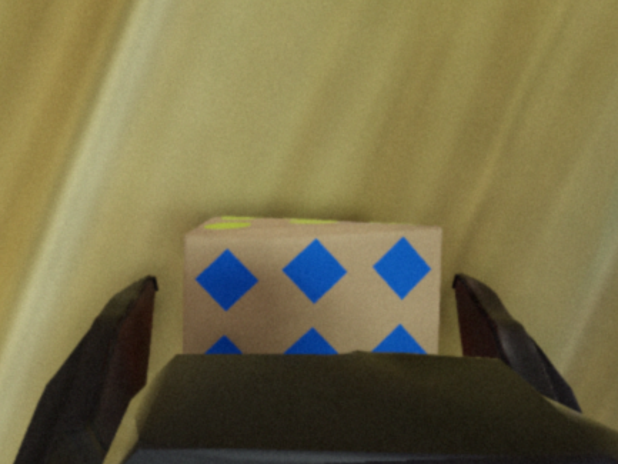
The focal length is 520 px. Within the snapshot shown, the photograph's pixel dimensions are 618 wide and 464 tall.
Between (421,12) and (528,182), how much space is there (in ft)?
0.205

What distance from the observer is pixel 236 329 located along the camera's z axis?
0.358 feet

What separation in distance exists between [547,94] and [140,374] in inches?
5.70

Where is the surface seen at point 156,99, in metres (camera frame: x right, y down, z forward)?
(-0.048, -0.041, 0.164)

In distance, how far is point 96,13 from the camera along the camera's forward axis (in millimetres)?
163

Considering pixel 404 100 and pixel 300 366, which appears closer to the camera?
pixel 300 366

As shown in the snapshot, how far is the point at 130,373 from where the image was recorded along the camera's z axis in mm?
119

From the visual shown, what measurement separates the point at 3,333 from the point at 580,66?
0.200m

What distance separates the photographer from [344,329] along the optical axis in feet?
0.361

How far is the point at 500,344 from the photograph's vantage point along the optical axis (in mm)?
112

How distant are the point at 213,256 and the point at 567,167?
0.393ft

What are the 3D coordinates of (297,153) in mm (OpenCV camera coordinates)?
(-4, -25, 165)

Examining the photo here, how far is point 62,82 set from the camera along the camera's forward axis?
0.535 feet

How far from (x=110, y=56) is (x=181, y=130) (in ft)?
0.104

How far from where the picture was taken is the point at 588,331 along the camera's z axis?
168 mm

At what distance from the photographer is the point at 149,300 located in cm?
13.7

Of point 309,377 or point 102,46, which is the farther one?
point 102,46

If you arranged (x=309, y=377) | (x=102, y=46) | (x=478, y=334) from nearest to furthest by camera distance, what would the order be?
(x=309, y=377) < (x=478, y=334) < (x=102, y=46)

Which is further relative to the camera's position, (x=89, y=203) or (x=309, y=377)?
(x=89, y=203)

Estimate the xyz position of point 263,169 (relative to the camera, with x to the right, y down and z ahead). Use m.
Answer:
(-0.014, -0.020, 0.165)

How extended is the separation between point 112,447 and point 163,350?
0.135m

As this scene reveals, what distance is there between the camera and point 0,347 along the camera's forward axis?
16.5 cm

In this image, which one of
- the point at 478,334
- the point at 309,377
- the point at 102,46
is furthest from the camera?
the point at 102,46
